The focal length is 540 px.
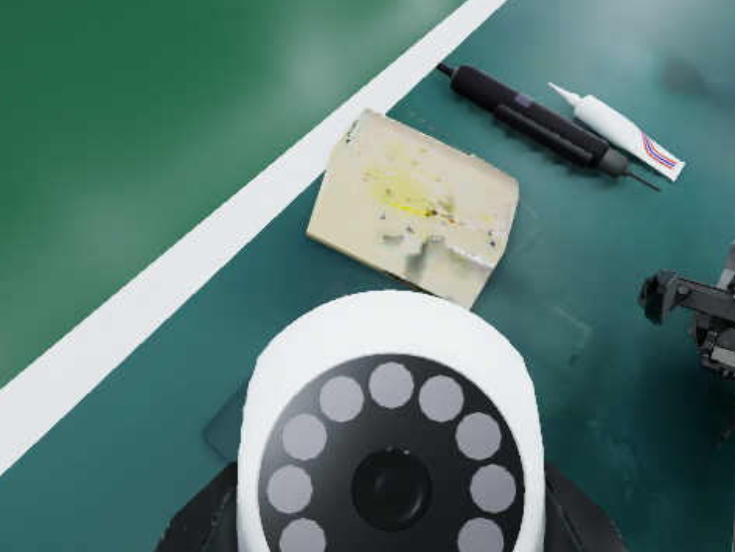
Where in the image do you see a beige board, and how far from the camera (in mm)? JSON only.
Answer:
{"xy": [448, 271], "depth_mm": 430}

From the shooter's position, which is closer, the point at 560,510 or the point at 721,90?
the point at 560,510

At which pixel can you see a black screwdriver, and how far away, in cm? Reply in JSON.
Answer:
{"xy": [494, 97], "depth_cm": 56.0}

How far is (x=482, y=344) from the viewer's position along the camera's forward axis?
11.4cm

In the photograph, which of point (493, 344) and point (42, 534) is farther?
point (42, 534)

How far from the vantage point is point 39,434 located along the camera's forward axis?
310mm

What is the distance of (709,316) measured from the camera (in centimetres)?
32.1

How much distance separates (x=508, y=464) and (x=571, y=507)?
0.013 metres

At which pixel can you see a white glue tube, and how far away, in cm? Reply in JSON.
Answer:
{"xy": [662, 162], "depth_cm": 57.8}

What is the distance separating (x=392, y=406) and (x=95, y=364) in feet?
0.946

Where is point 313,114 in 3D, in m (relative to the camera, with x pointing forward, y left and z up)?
(0.527, 0.053, 0.159)

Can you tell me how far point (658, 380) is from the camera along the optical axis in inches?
16.17

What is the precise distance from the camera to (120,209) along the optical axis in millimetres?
414

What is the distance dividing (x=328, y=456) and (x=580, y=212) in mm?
468

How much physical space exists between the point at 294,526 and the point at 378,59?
58.3cm

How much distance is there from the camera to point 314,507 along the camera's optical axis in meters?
0.108

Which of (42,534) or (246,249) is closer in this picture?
(42,534)

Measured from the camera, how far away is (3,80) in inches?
18.67

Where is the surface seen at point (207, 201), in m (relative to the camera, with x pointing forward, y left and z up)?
(0.435, 0.128, 0.060)

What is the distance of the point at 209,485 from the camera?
111 mm
